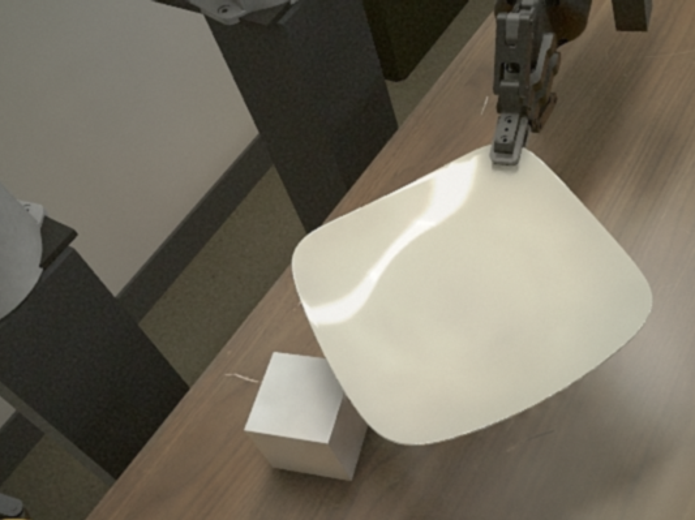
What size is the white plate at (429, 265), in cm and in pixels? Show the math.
Actual size: about 21.2 cm
Edges: (329, 365), (604, 228)
Size in pixels = sqrt((604 - 329)^2 + (365 - 228)^2) = 307 px
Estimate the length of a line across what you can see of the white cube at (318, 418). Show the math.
Actual size: about 9.0 cm
Edges: (255, 400), (365, 432)
Size in pixels = sqrt((365 - 255)^2 + (432 - 400)^2) = 115 px
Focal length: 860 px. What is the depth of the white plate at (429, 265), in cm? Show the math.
Depth = focal length * actual size / size in pixels = 860 * 21.2 / 307 = 59.4 cm
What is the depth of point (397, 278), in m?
0.625
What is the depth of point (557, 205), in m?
0.622
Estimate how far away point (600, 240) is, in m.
0.592
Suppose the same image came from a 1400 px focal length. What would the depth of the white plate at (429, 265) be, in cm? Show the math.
Depth = focal length * actual size / size in pixels = 1400 * 21.2 / 307 = 96.7 cm
